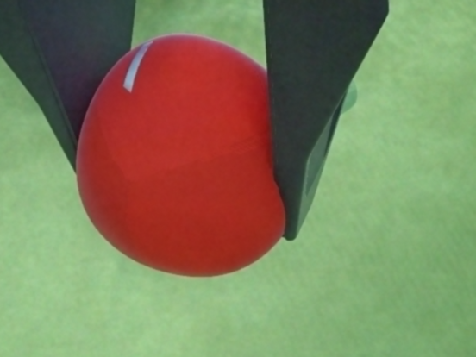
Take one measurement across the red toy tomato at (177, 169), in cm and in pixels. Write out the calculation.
Real size ≈ 5.1 cm
Edges: (160, 36), (191, 276)
Size in pixels = √((191 - 160)² + (276 - 36)²) = 242 px
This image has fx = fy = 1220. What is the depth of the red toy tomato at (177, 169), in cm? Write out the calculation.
Depth = focal length · real size / size in pixels = 1220 · 5.1 / 242 = 25.7 cm
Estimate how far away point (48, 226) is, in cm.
33.8
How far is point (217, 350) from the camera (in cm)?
30.5
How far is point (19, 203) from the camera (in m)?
0.345
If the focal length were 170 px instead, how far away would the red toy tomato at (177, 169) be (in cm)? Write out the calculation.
Depth = focal length · real size / size in pixels = 170 · 5.1 / 242 = 3.6 cm
